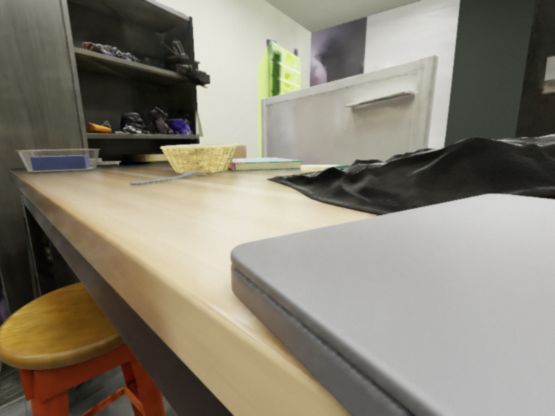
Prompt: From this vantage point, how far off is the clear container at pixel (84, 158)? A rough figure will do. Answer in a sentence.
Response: Seen from the camera, the clear container at pixel (84, 158) lies at a depth of 28 inches.

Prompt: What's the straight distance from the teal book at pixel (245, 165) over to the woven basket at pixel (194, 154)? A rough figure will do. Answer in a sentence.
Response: The real-world distance between the teal book at pixel (245, 165) and the woven basket at pixel (194, 154) is approximately 5 inches.

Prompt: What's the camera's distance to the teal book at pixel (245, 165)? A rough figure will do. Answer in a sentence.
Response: From the lens, the teal book at pixel (245, 165) is about 25 inches away.

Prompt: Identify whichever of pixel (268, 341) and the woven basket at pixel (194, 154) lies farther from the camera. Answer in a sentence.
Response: For pixel (268, 341) versus the woven basket at pixel (194, 154), the deeper object is the woven basket at pixel (194, 154).

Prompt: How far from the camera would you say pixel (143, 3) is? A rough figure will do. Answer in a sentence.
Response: The picture puts pixel (143, 3) at a depth of 55 inches.

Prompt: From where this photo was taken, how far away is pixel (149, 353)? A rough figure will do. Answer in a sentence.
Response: From the viewpoint of this photo, pixel (149, 353) is 7 inches away.

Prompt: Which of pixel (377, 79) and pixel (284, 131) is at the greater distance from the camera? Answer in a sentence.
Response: For pixel (377, 79) versus pixel (284, 131), the deeper object is pixel (284, 131).

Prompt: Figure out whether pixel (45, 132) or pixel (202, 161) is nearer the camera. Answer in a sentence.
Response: Of pixel (202, 161) and pixel (45, 132), the lower depth value goes to pixel (202, 161).

